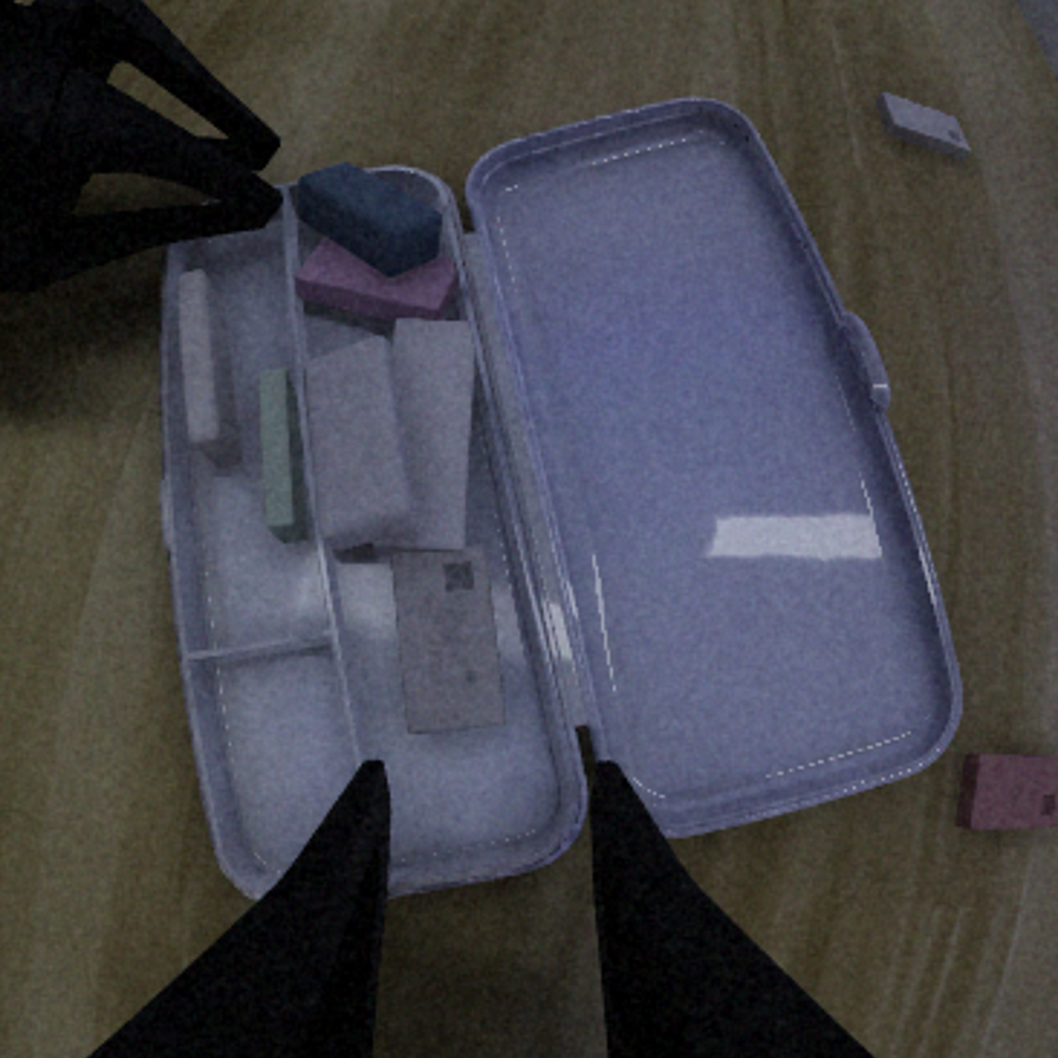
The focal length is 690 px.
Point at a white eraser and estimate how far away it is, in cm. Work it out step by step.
Location: (452, 643)
Edges: (438, 552), (457, 730)
Size in pixels = √((457 - 438)² + (730 - 552)²) = 179 px
Actual size ≈ 4.3 cm
Depth = focal length · actual size / size in pixels = 690 · 4.3 / 179 = 16.6 cm
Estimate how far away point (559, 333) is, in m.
0.190
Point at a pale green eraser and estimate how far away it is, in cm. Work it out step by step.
Location: (284, 463)
Edges: (274, 370), (287, 543)
Size in pixels = √((287 - 274)² + (543 - 370)²) = 173 px
Actual size ≈ 4.4 cm
Depth = focal length · actual size / size in pixels = 690 · 4.4 / 173 = 17.5 cm
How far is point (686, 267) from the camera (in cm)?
18.5
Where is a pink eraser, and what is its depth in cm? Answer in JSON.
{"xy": [377, 296], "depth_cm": 17.7}
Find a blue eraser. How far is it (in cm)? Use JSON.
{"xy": [328, 198], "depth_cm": 17.4}
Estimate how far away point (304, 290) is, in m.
0.181
